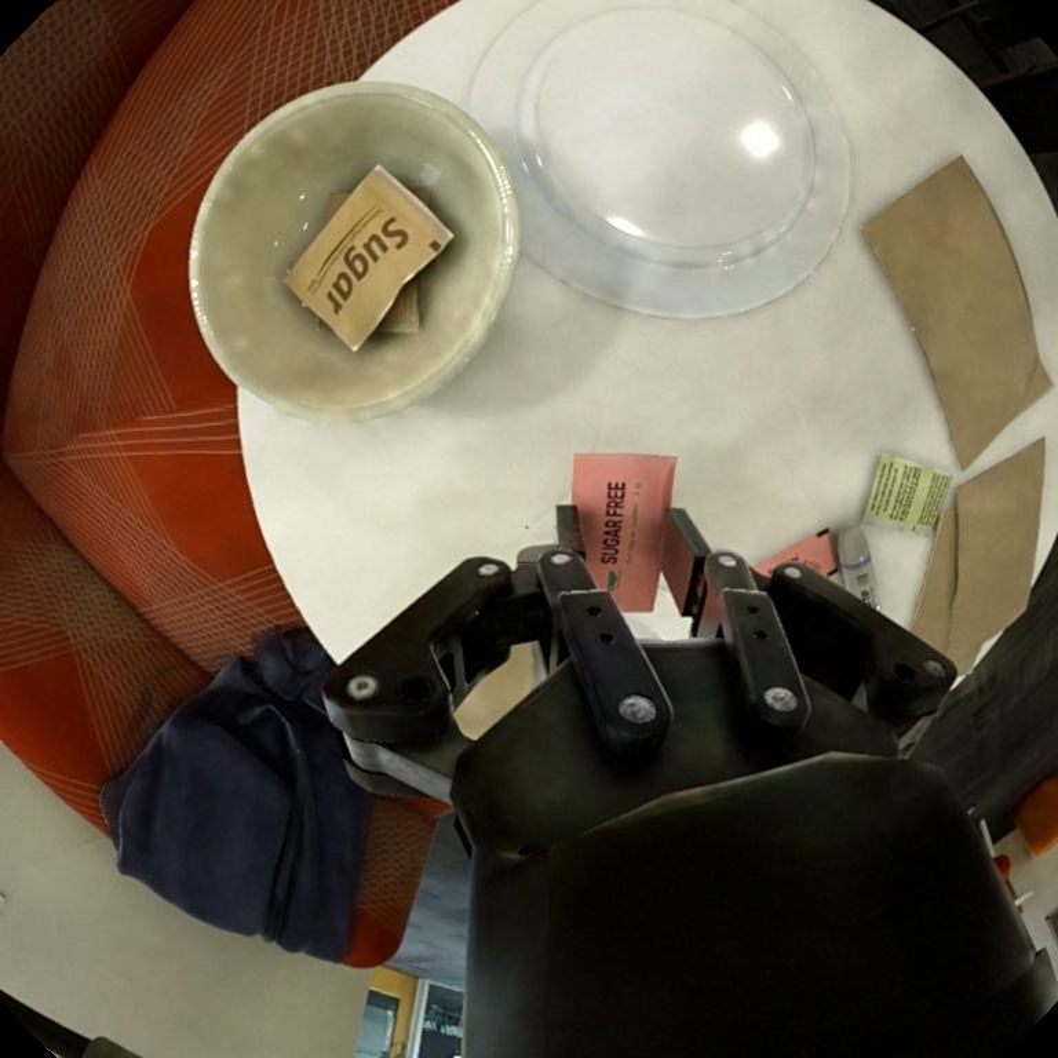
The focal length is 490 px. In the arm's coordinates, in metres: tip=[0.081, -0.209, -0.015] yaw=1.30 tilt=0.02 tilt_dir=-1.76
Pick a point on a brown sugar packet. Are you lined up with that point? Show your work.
Brown sugar packet: at (380, 250)
Going straight down, the gripper lands at: (598, 465)
Error right in the picture ≈ -0.096 m
Error up in the picture ≈ 0.101 m
Picture right, in the arm's axes = (cos(yaw), sin(yaw)) = (cos(1.30), sin(1.30)) = (0.267, 0.964)
Picture up, in the arm's axes = (-sin(yaw), cos(yaw)) = (-0.964, 0.267)
Move = error right * picture right + error up * picture up = -0.096 * (0.267, 0.964) + 0.101 * (-0.964, 0.267) = (-0.123, -0.066) m
Goal = tip + move = (0.081, -0.209) + (-0.123, -0.066) = (-0.042, -0.275) m
Distance to move = sqrt((-0.123)^2 + (-0.066)^2) = 0.140 m
Lined up (within 0.02 m)? 0.140 >= 0.02, so no
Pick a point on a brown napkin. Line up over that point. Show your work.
Brown napkin: at (965, 283)
Going straight down, the gripper lands at: (598, 465)
Error right in the picture ≈ 0.210 m
Error up in the picture ≈ 0.129 m
Picture right, in the arm's axes = (cos(yaw), sin(yaw)) = (cos(1.30), sin(1.30)) = (0.267, 0.964)
Picture up, in the arm's axes = (-sin(yaw), cos(yaw)) = (-0.964, 0.267)
Move = error right * picture right + error up * picture up = 0.210 * (0.267, 0.964) + 0.129 * (-0.964, 0.267) = (-0.068, 0.237) m
Goal = tip + move = (0.081, -0.209) + (-0.068, 0.237) = (0.013, 0.028) m
Distance to move = sqrt((-0.068)^2 + 0.237^2) = 0.247 m
Lined up to begin with (within 0.02 m)? 0.247 >= 0.02, so no
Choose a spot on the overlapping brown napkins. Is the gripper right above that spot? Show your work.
Overlapping brown napkins: at (992, 572)
Going straight down, the gripper lands at: (598, 465)
Error right in the picture ≈ 0.316 m
Error up in the picture ≈ -0.057 m
Picture right, in the arm's axes = (cos(yaw), sin(yaw)) = (cos(1.30), sin(1.30)) = (0.267, 0.964)
Picture up, in the arm's axes = (-sin(yaw), cos(yaw)) = (-0.964, 0.267)
Move = error right * picture right + error up * picture up = 0.316 * (0.267, 0.964) + (-0.057) * (-0.964, 0.267) = (0.139, 0.289) m
Goal = tip + move = (0.081, -0.209) + (0.139, 0.289) = (0.220, 0.080) m
Distance to move = sqrt(0.139^2 + 0.289^2) = 0.321 m
Lined up (within 0.02 m)? 0.321 >= 0.02, so no
